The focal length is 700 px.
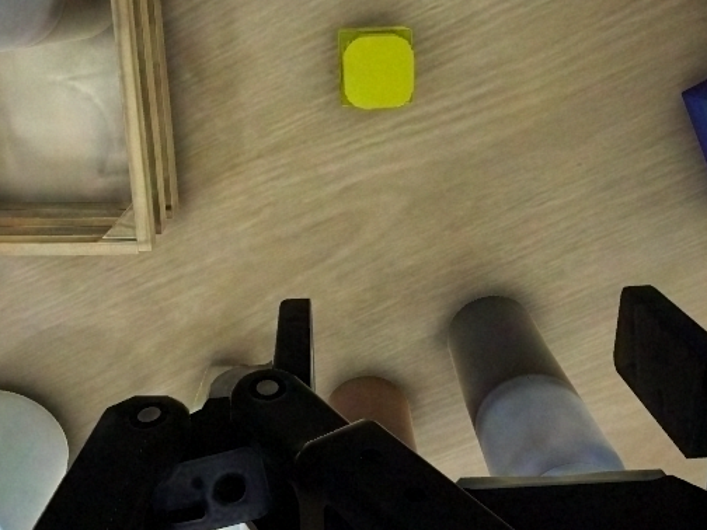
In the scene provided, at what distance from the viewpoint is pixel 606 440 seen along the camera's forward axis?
0.865ft

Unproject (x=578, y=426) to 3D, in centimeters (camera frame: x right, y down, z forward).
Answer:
(8.4, 6.0, 26.2)

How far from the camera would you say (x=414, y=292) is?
1.243 ft

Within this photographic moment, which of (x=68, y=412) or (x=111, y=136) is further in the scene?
(x=68, y=412)

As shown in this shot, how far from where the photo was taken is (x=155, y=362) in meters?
0.39

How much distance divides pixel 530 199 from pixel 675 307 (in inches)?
8.73

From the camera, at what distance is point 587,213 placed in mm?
366

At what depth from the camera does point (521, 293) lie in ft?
1.25

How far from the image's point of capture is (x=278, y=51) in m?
0.33

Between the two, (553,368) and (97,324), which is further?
(97,324)

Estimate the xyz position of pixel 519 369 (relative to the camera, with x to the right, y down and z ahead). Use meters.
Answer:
(0.072, 0.045, 0.303)

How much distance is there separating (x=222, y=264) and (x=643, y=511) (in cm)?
30.2

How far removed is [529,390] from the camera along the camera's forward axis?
28.7 cm

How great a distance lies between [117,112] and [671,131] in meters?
0.27

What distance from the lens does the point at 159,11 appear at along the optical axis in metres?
0.32

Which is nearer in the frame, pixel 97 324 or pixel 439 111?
pixel 439 111

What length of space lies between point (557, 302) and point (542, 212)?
0.05 m
